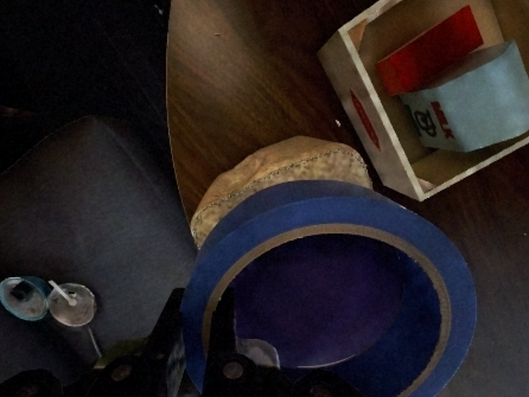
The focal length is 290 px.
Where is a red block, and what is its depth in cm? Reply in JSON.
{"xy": [431, 57], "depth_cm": 20.7}
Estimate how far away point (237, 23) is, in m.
0.230
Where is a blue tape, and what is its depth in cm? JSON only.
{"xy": [394, 372], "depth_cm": 11.0}
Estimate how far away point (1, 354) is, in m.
0.956
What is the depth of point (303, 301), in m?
0.128
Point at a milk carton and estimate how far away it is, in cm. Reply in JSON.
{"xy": [491, 115], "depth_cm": 18.2}
